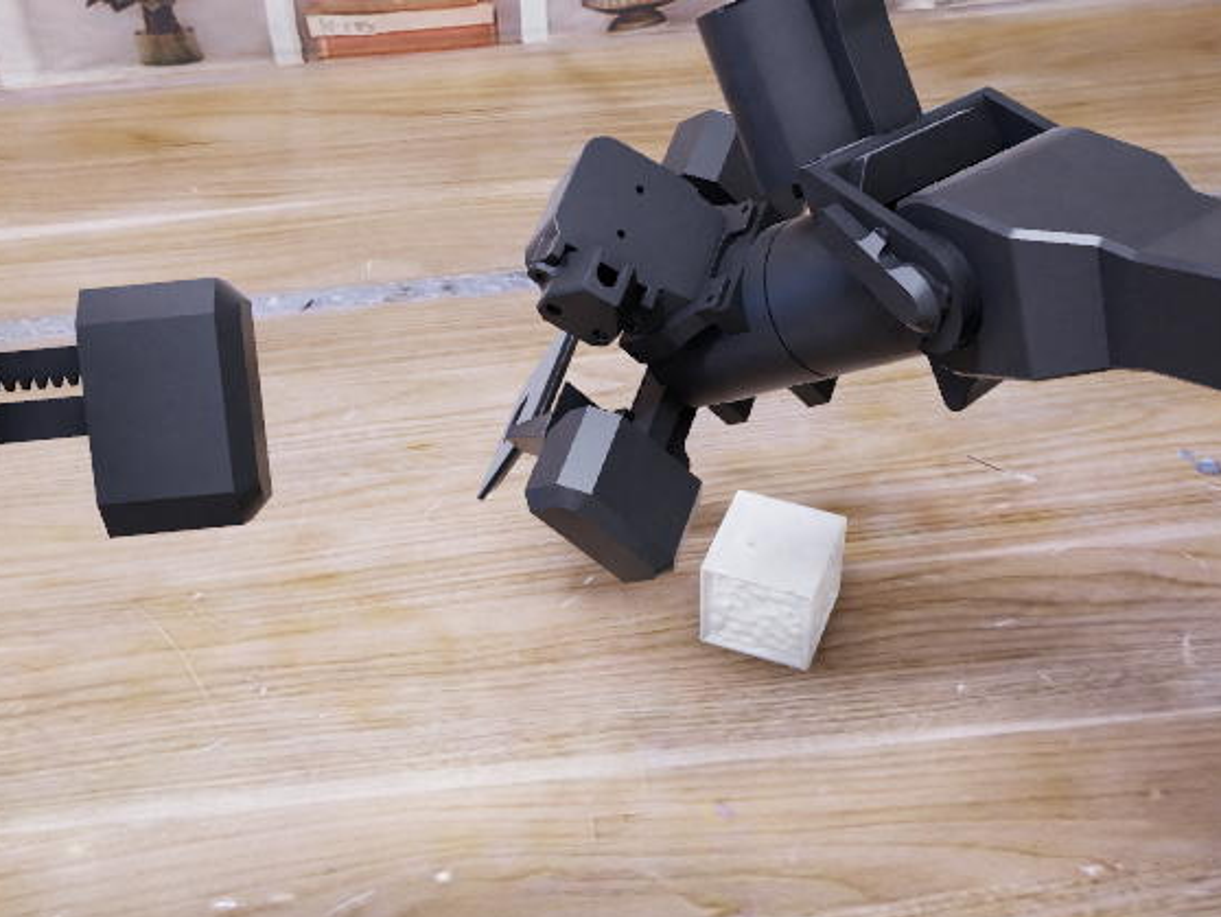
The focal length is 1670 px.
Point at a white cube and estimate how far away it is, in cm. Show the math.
Location: (762, 611)
Edges: (748, 654), (791, 503)
Apparent span = sqrt((791 - 748)^2 + (654 - 503)^2) = 157 px
Real span ≈ 7.4 cm
Distance = focal length * real span / apparent span = 1670 * 7.4 / 157 = 78.7 cm
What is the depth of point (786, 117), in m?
0.528
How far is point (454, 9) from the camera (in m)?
1.163
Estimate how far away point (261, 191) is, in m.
1.071
